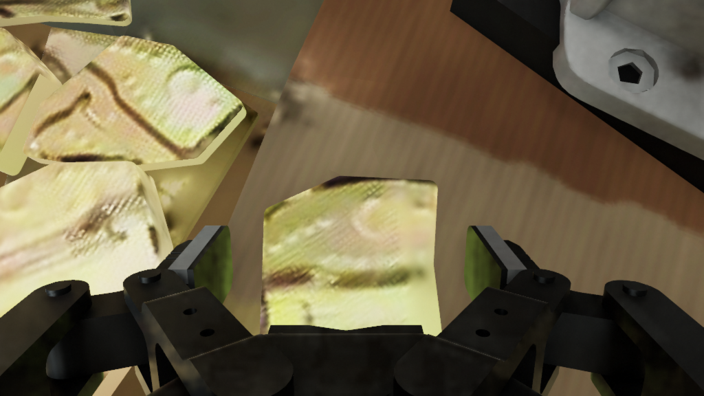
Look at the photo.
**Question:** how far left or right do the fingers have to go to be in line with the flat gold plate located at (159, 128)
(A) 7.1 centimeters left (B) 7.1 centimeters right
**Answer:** (A)

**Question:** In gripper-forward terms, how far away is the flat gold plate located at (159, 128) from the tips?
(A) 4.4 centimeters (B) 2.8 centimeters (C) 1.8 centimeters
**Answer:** (B)

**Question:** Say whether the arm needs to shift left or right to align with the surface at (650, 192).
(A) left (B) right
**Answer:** (B)

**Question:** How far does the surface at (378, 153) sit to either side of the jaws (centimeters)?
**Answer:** 1.1 centimeters right

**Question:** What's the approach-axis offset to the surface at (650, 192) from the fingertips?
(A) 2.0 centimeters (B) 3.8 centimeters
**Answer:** (A)

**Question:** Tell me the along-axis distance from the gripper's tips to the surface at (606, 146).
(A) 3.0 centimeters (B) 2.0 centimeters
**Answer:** (A)

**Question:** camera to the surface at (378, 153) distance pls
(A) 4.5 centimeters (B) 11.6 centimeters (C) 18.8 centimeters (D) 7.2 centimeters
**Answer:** (C)

